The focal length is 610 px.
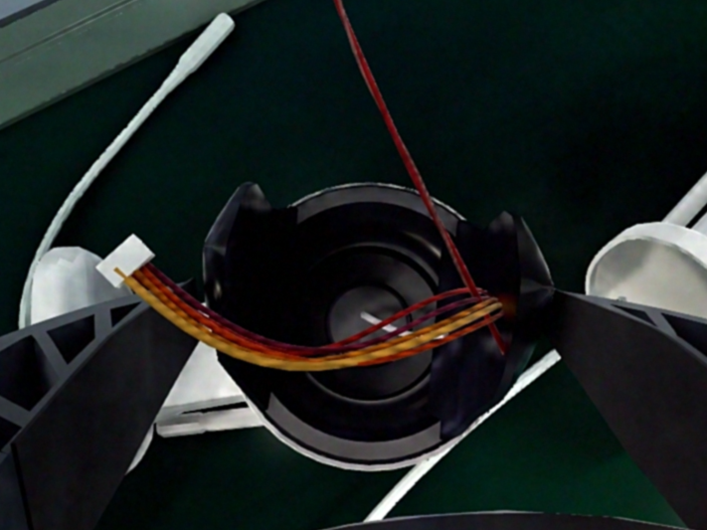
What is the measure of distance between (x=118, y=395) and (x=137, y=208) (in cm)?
18.4

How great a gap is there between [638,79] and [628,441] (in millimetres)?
229

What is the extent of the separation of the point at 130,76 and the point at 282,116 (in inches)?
2.95

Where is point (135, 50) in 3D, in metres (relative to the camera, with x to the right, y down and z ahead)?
(-0.102, -0.100, 0.284)

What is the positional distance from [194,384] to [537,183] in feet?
0.56

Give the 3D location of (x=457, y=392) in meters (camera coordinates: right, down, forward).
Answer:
(0.030, 0.036, 0.175)

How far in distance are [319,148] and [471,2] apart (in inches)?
4.15

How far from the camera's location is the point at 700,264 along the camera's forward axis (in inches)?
7.21

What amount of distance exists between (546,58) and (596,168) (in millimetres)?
59

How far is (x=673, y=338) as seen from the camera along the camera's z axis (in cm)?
10.1

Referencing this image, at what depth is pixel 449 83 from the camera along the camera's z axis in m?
0.29

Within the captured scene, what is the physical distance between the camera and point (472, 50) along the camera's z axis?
0.954ft

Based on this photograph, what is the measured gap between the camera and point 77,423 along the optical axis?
87mm

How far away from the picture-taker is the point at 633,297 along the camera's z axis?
23.4 centimetres

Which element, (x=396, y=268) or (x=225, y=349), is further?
(x=396, y=268)

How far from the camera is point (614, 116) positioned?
283 mm

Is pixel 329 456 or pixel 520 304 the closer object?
pixel 520 304

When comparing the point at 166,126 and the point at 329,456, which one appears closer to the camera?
the point at 329,456

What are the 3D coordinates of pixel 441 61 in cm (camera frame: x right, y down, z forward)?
(4.1, -9.6, 28.9)

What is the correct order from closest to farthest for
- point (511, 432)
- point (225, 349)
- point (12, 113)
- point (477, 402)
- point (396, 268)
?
1. point (225, 349)
2. point (477, 402)
3. point (396, 268)
4. point (511, 432)
5. point (12, 113)

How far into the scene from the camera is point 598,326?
0.12 m

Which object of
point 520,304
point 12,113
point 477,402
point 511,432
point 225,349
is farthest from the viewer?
point 12,113

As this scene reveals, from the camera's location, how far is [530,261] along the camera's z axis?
0.432 ft
